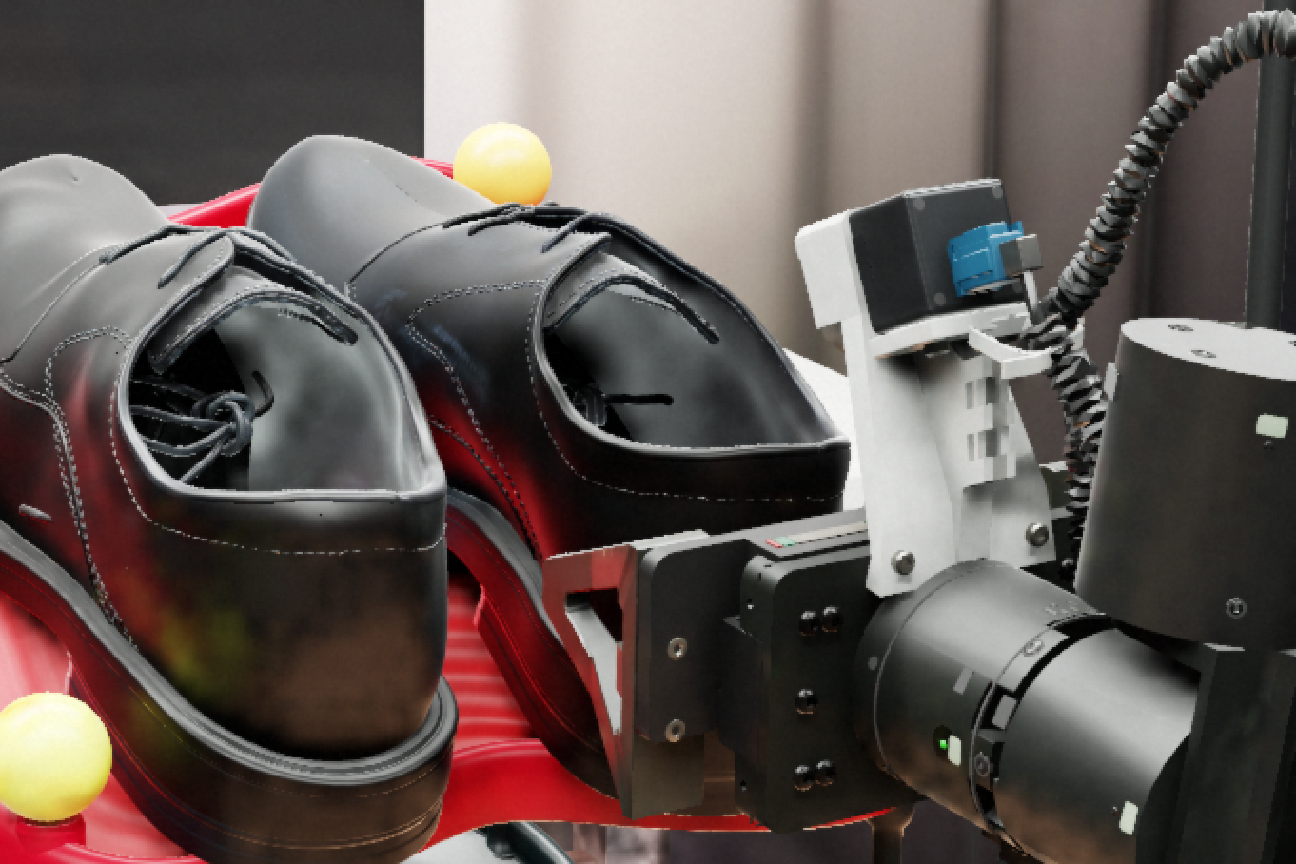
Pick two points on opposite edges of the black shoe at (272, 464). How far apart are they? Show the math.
True size ≈ 11.2 cm
Opposite edges: (51, 628), (407, 365)
Size in pixels = √((407 − 51)² + (628 − 365)²) = 443 px
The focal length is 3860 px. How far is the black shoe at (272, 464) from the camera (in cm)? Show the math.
Distance = focal length × true size / size in pixels = 3860 × 11.2 / 443 = 97.6 cm
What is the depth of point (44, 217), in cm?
106.4
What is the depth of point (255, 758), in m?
0.916
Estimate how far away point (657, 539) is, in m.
0.888
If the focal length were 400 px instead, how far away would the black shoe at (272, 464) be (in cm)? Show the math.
Distance = focal length × true size / size in pixels = 400 × 11.2 / 443 = 10.1 cm
